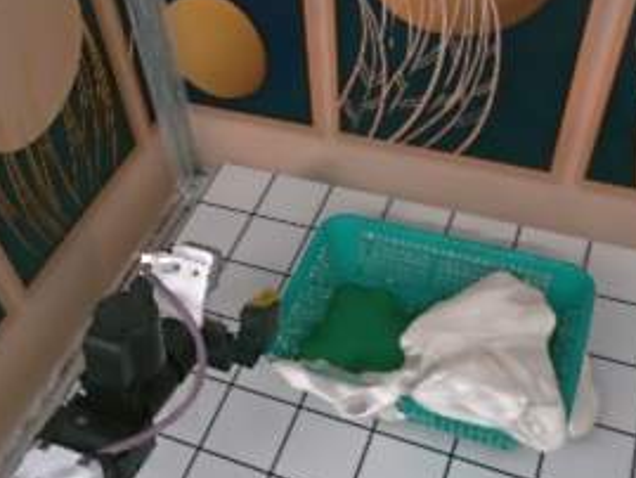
What's the distance to point <72, 315> from the camera position in m? Digits only.
1.127

What's the distance to the teal plastic basket at <570, 282> from the camera position in m? Digits only.
0.985

What's the distance to point <384, 363> from the camera position in m? Digits only.
0.948

What's the distance to point <183, 173> from the camera position in m? Digits only.
1.330

What's the distance to point <50, 270> from the camera position in m? Digits only.
1.051

What's the distance to point <131, 202> from the camera position in m? Digits only.
1.217

Tell me the distance from the viewpoint to point <268, 192>. (in m) Digits only.
1.256

